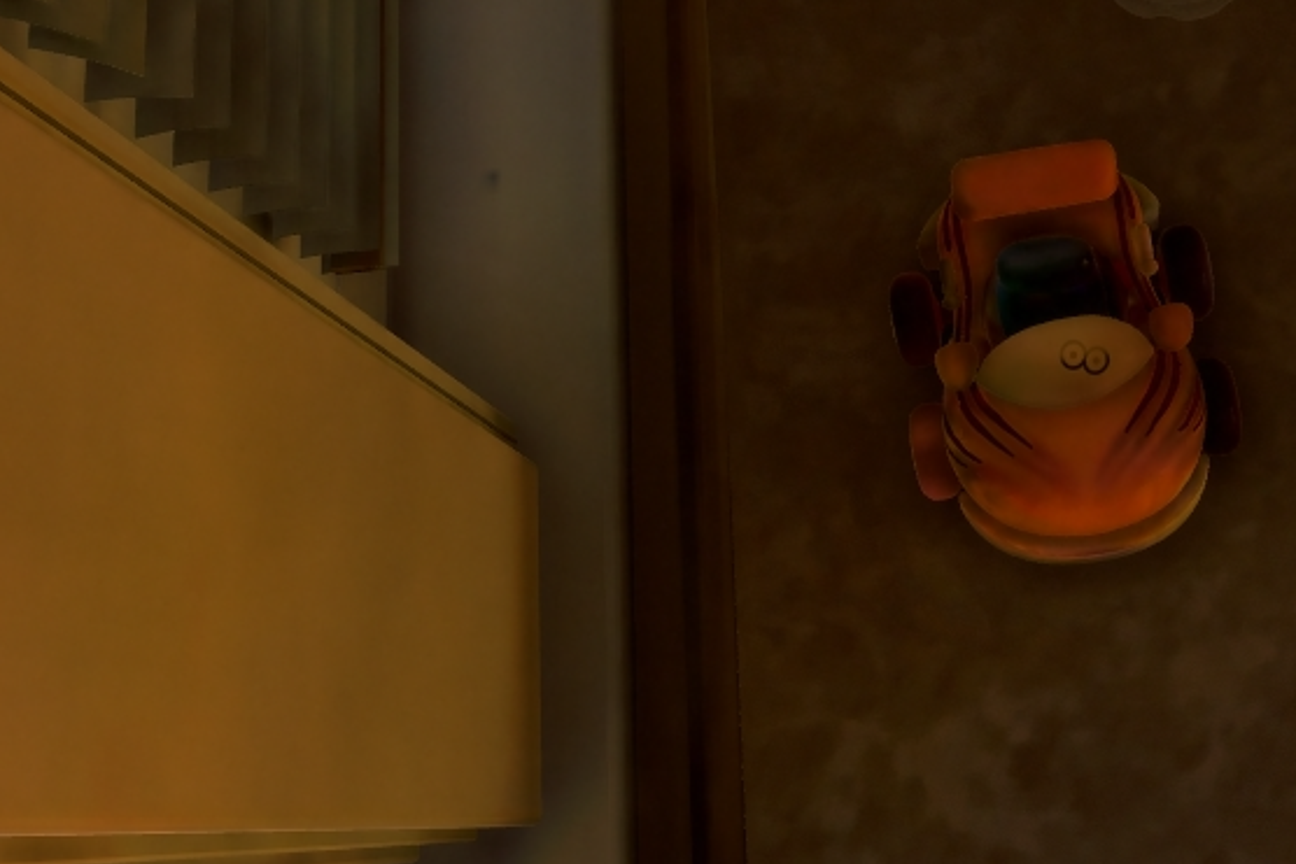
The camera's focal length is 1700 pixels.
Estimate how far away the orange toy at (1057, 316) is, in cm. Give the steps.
Physical size ≈ 12.1 cm
Opposite edges: (1031, 149), (1096, 561)
Size in the image = √((1096 − 1031)² + (561 − 149)²) = 417 px
Depth = focal length × physical size ÷ size in the image = 1700 × 12.1 ÷ 417 = 49.3 cm
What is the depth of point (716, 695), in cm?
99.6
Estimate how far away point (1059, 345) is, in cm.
47.0
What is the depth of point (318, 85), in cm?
46.7
